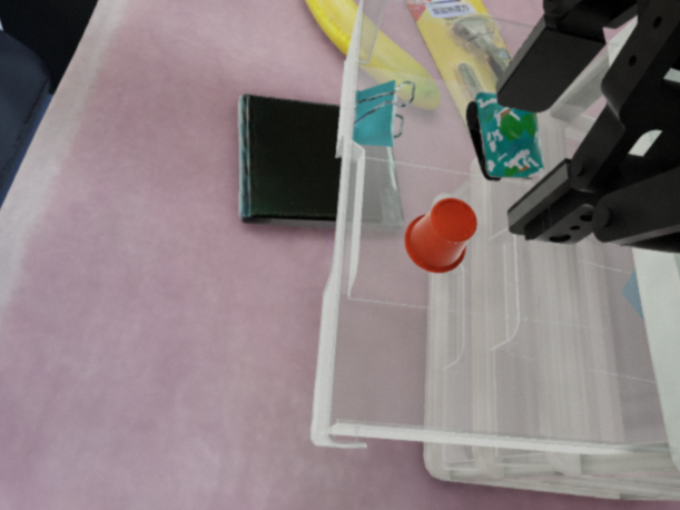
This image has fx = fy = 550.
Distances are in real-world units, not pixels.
point (115,270) to point (35,468) straight line ... 11.6 centimeters.
point (35,468) depth ... 29.8 centimeters.
point (485,129) observed depth ... 27.5 centimeters.
dist the small red cup at (427,241) to the teal binder clip at (377,124) ... 6.9 centimeters.
the teal binder clip at (377,124) camera depth ... 27.4 centimeters.
the small red cup at (427,241) or point (258,88) farther away ... Point (258,88).
